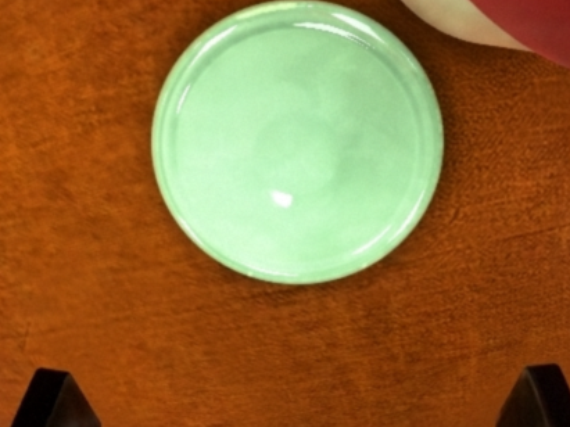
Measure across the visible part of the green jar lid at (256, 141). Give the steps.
True span ≈ 8.3 cm
Edges: (151, 141), (443, 141)
Apparent span = 443 − 151 = 292 px
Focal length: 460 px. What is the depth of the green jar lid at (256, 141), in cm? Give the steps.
Depth = focal length × true span ÷ apparent span = 460 × 8.3 ÷ 292 = 13.1 cm
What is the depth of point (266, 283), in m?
0.154
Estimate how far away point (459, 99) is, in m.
0.130
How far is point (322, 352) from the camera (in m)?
0.165
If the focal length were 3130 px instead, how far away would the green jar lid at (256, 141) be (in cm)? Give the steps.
Depth = focal length × true span ÷ apparent span = 3130 × 8.3 ÷ 292 = 89.0 cm
